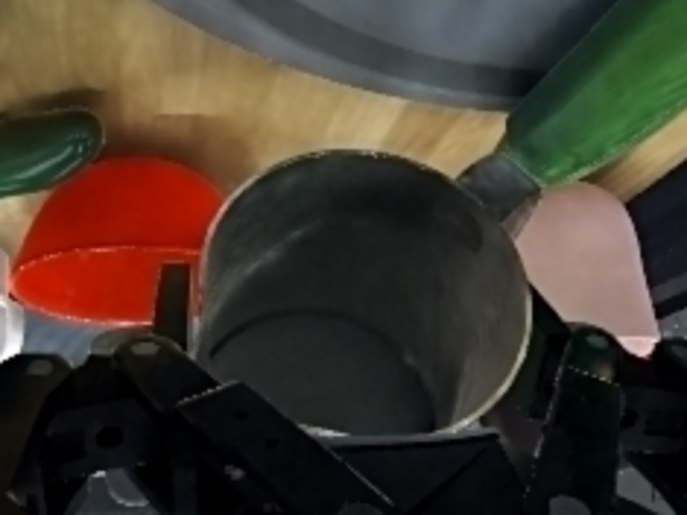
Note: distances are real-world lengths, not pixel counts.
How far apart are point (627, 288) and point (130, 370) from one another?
265 mm

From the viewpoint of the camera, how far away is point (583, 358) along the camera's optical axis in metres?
0.124

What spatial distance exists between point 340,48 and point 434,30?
0.106 ft

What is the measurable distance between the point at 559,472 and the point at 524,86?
191 mm

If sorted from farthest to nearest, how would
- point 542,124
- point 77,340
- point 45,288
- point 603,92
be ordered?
point 77,340 → point 45,288 → point 542,124 → point 603,92

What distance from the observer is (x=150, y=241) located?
239 millimetres

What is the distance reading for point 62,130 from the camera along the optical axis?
0.722ft

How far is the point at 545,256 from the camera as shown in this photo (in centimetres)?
31.0

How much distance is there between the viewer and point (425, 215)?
6.74 inches

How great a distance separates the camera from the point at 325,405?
211 mm

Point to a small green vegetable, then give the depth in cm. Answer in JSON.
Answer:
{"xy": [7, 144], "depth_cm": 22.5}

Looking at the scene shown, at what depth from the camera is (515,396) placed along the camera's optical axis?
152mm

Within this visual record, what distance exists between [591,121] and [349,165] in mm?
98

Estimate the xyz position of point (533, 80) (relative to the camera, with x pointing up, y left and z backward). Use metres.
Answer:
(0.065, -0.072, -0.250)

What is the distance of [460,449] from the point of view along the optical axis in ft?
0.338

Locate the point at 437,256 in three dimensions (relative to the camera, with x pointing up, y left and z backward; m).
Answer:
(0.000, -0.024, -0.178)

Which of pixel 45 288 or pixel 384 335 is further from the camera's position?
pixel 45 288

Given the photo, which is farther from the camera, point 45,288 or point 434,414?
point 45,288
